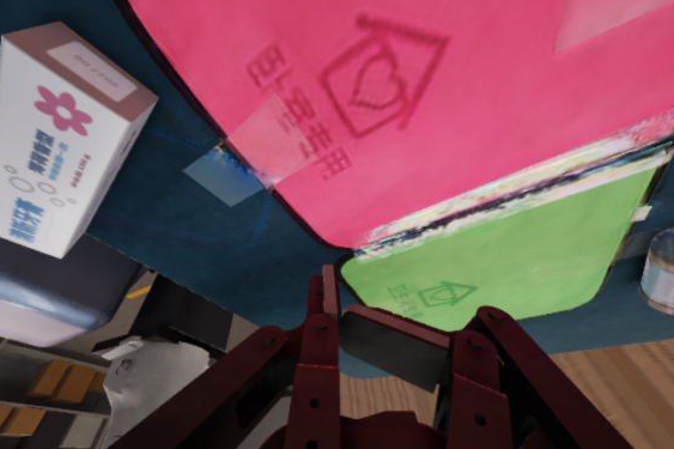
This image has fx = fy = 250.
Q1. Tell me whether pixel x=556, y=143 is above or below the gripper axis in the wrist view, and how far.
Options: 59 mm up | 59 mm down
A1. 59 mm up

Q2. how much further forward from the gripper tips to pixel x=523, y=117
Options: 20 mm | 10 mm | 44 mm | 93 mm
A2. 93 mm

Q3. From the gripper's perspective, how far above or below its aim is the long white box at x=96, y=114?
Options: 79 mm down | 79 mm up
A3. 79 mm up

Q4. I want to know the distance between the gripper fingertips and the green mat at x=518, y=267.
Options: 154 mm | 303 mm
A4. 303 mm

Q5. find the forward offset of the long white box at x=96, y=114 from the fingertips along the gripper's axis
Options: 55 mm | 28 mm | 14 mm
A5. 55 mm

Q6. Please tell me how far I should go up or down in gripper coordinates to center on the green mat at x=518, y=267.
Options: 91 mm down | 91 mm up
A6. 91 mm down

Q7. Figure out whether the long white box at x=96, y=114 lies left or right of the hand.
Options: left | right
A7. left

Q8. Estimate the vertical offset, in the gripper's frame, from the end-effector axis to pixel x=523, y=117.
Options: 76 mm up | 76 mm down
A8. 76 mm up

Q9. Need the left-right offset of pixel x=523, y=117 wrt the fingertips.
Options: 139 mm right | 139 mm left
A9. 139 mm right

